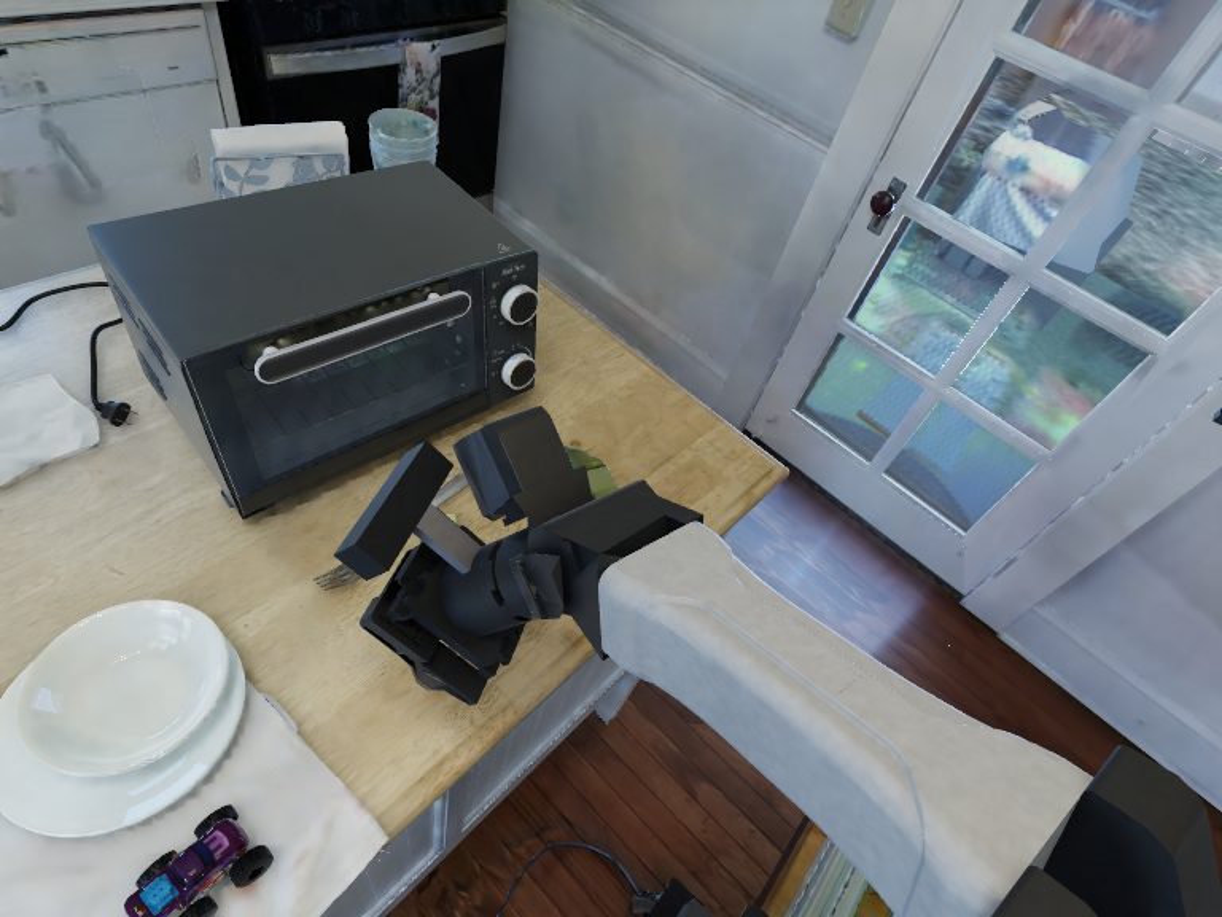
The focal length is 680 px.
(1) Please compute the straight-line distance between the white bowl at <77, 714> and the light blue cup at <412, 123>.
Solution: ~32.3 inches
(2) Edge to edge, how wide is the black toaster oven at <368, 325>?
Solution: ~15.1 inches
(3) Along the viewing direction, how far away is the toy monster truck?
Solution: ~18.2 inches
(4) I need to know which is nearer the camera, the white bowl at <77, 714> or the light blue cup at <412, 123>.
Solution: the white bowl
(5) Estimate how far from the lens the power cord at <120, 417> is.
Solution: ~28.3 inches
